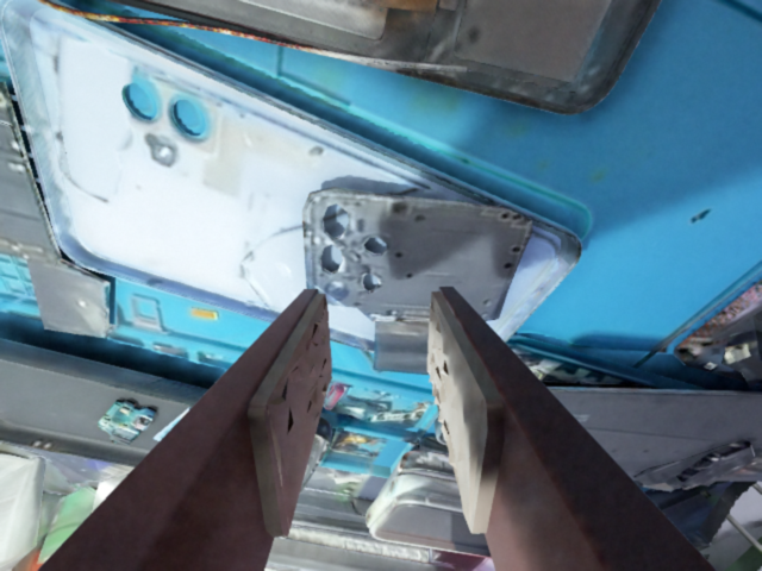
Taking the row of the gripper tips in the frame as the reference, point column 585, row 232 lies above it.
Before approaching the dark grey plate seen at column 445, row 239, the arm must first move 21 mm right and 19 mm up.
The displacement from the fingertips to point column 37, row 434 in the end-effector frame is 189 mm left, 94 mm down and 60 mm forward.
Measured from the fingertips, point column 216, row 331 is 94 mm away.
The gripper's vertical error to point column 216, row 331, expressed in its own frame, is 26 mm down.
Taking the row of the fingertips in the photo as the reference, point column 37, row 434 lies below it.
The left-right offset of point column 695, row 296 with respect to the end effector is 122 mm right.
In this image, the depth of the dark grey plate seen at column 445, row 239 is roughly 94 mm.
